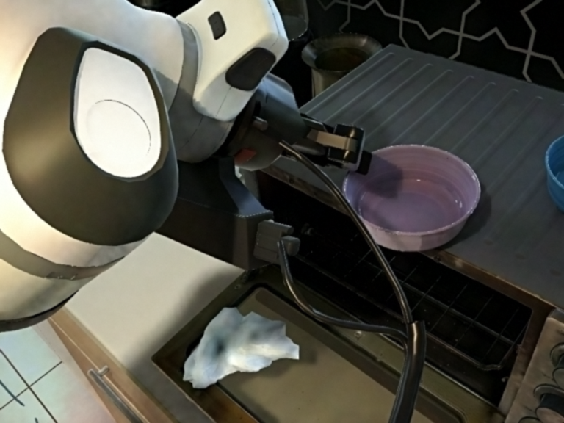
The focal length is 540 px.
The distance from the camera to point x=53, y=189 is 22.7 cm.
The camera is separated from the crumpled cloth at x=232, y=352 by 59.9 cm.
The depth of the oven rack at x=517, y=340 is 49.7 cm.
The range from the camera to point x=423, y=385 is 57.5 cm.
